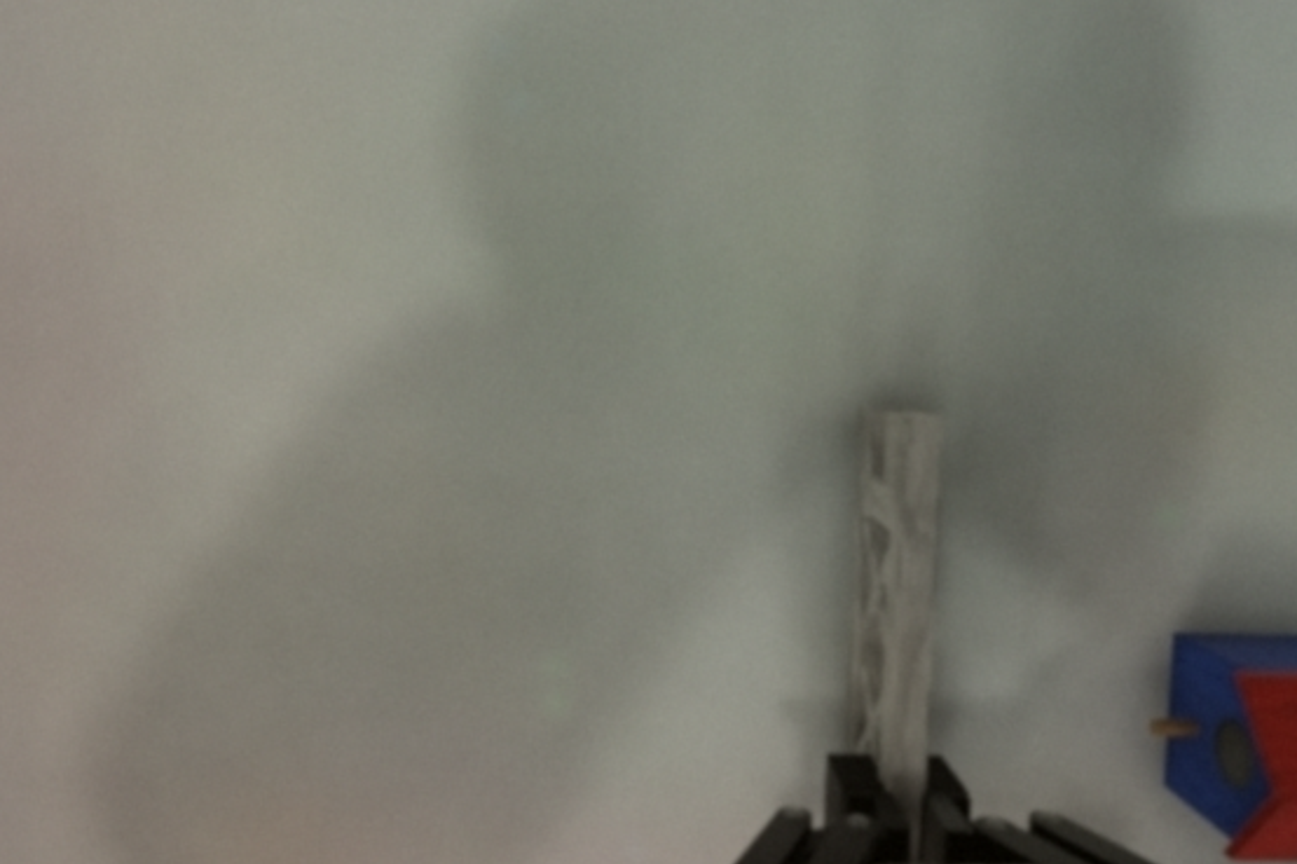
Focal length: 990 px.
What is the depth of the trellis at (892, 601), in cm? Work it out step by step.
True size ≈ 6.7 cm
Edges: (884, 785), (901, 410)
Size in pixels = √((901 - 884)² + (785 - 410)²) = 375 px
Distance from the camera = focal length · true size / size in pixels = 990 · 6.7 / 375 = 17.7 cm
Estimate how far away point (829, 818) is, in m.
0.185
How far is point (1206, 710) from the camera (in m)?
0.198
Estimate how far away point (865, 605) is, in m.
0.201
